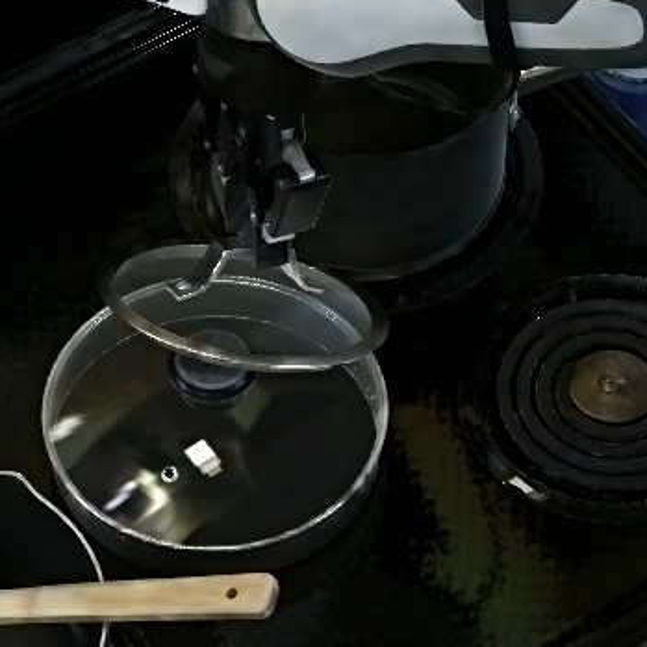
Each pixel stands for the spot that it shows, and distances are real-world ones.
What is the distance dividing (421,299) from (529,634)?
253 mm

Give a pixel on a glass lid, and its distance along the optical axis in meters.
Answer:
[165, 295], 2.311 meters

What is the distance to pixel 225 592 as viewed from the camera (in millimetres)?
2099

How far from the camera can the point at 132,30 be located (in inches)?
100.16

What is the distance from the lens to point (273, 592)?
2.09m

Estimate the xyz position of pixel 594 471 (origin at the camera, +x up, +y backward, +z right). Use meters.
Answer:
(-0.090, -2.377, 0.165)

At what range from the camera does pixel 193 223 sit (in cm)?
244.7

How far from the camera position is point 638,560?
2.29m

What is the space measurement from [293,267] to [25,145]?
0.809ft

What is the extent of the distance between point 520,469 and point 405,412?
0.261 ft

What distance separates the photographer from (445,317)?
7.895 feet

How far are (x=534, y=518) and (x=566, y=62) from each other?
390mm

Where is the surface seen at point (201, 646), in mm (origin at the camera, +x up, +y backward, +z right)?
(-186, -2254, -70)

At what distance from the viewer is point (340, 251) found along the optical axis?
2391 mm

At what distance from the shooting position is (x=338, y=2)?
2026mm
